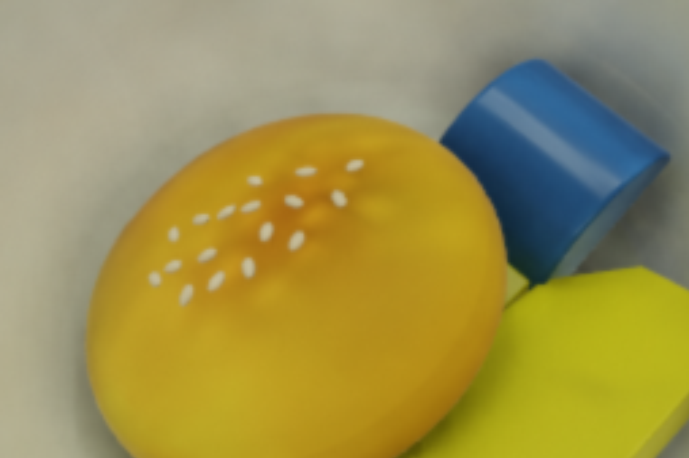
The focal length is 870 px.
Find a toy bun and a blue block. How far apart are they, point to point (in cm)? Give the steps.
Toy bun: pixel (275, 272), depth ≈ 11.9 cm
Blue block: pixel (538, 185), depth ≈ 14.2 cm
Gap in the image plane ≈ 4.2 cm
Depth gap = 14.2 - 11.9 = 2.3 cm
Straight-line distance = √(gap in the image plane² + depth gap²) = √(4.2² + 2.3²) = 4.8 cm
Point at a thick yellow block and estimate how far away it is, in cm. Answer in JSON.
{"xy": [565, 418], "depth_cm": 12.4}
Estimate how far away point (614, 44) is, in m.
0.15
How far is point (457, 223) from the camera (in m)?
0.12
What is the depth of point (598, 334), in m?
0.14
